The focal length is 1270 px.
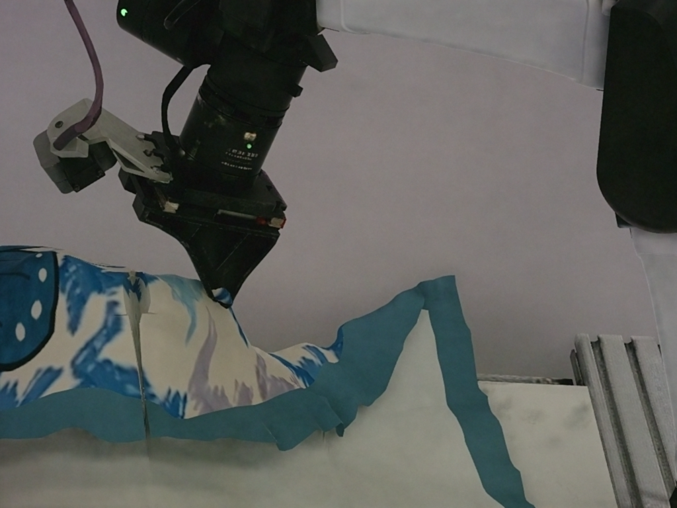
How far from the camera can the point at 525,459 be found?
99.2 centimetres

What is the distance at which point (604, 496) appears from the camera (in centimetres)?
96.9

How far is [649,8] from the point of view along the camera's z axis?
2.002 ft

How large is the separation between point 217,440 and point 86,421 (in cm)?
15.8

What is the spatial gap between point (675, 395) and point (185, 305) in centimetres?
31.2

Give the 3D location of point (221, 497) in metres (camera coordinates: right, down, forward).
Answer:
(-0.077, 0.161, 0.838)

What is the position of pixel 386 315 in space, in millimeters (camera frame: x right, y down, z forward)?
(38, 49, 1002)

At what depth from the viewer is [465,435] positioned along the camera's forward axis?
0.967 metres

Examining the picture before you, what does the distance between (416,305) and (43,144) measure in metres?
0.343

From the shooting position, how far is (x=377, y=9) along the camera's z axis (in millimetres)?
709

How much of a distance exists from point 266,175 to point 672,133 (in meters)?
0.326

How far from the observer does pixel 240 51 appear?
0.777m

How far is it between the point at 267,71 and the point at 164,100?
7.8 cm

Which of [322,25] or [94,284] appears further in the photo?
[94,284]

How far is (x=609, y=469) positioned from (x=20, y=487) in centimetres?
45.8

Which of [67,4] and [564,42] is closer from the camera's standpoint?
[564,42]

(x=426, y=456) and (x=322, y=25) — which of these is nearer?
(x=322, y=25)

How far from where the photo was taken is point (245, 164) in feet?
2.658

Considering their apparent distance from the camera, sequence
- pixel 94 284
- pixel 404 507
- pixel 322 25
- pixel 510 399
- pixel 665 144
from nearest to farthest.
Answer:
1. pixel 665 144
2. pixel 322 25
3. pixel 94 284
4. pixel 404 507
5. pixel 510 399

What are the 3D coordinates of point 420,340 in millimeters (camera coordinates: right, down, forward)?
(66, 70, 1023)

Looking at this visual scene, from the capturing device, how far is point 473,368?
1032 millimetres

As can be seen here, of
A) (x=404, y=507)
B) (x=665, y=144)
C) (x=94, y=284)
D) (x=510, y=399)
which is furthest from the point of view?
(x=510, y=399)

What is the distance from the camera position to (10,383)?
75.4cm
